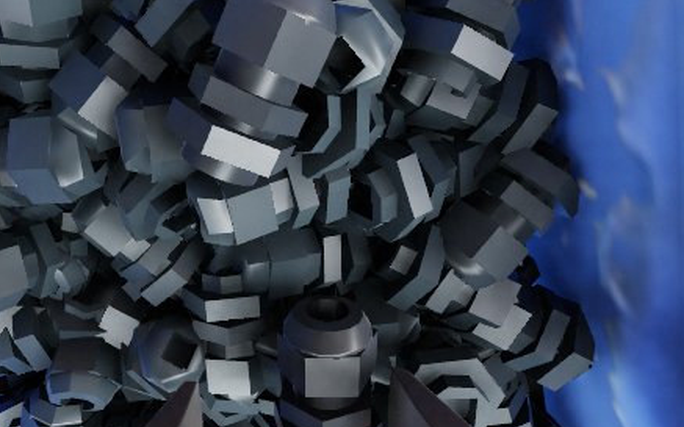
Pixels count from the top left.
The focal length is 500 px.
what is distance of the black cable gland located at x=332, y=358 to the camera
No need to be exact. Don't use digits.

Ten centimetres

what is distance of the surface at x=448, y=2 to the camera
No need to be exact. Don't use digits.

Nine centimetres

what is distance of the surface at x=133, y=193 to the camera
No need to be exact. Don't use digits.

Ten centimetres

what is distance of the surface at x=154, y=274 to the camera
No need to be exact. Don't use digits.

Twelve centimetres

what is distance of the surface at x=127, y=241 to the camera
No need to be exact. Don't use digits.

Eleven centimetres

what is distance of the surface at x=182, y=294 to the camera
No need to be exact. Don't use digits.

Twelve centimetres

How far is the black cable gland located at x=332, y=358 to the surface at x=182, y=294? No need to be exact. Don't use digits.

Four centimetres

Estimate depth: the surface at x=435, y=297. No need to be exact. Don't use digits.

Twelve centimetres

